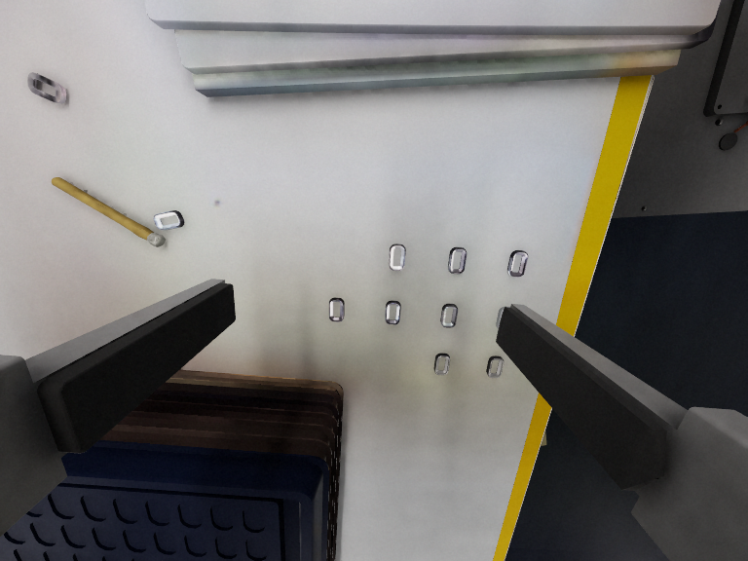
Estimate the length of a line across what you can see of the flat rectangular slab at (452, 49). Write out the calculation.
Real size ≈ 22.3 cm
Opposite edges: (182, 64), (710, 36)
Size in pixels = sqrt((710 - 182)^2 + (64 - 36)^2) = 529 px
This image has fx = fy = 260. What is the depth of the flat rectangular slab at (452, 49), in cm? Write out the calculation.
Depth = focal length * real size / size in pixels = 260 * 22.3 / 529 = 11.0 cm
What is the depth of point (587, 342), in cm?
100.1
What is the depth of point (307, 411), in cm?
15.2
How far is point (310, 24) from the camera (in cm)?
10.4
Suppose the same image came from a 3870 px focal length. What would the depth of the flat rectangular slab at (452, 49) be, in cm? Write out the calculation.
Depth = focal length * real size / size in pixels = 3870 * 22.3 / 529 = 163.1 cm
